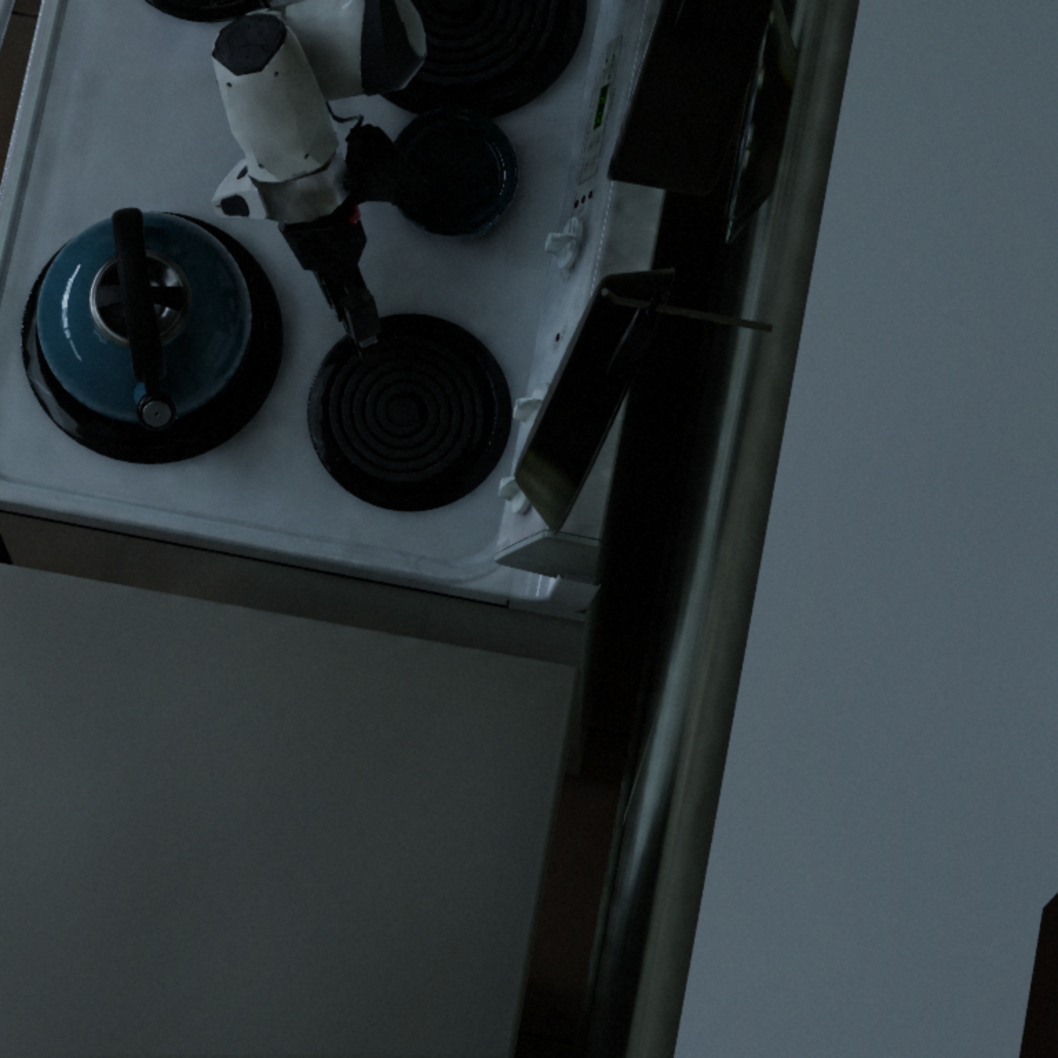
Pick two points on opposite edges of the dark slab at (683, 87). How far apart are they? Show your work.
Actual size ≈ 8.4 cm
Opposite edges: (636, 73), (740, 106)
Apparent size = √((740 - 636)² + (106 - 73)²) = 109 px
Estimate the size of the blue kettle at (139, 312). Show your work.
Actual size ≈ 19.8 cm
Opposite edges: (68, 241), (219, 392)
Apparent size = √((219 - 68)² + (392 - 241)²) = 214 px
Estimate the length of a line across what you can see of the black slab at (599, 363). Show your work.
Actual size ≈ 20.0 cm
Opposite edges: (534, 509), (640, 271)
Apparent size = √((640 - 534)² + (509 - 271)²) = 261 px
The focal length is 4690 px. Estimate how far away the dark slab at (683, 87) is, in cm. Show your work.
Depth = focal length · actual size / apparent size = 4690 · 8.4 / 109 = 361.4 cm
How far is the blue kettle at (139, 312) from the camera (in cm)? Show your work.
Depth = focal length · actual size / apparent size = 4690 · 19.8 / 214 = 433.9 cm
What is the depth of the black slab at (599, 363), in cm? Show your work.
Depth = focal length · actual size / apparent size = 4690 · 20.0 / 261 = 359.4 cm
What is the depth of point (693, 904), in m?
2.849
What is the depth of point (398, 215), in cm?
447.7
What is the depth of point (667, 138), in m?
3.565
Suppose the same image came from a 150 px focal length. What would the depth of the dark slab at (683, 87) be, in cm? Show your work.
Depth = focal length · actual size / apparent size = 150 · 8.4 / 109 = 11.6 cm
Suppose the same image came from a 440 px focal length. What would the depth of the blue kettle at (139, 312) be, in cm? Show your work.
Depth = focal length · actual size / apparent size = 440 · 19.8 / 214 = 40.7 cm
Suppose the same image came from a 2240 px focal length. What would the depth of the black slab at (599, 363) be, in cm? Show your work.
Depth = focal length · actual size / apparent size = 2240 · 20.0 / 261 = 171.6 cm
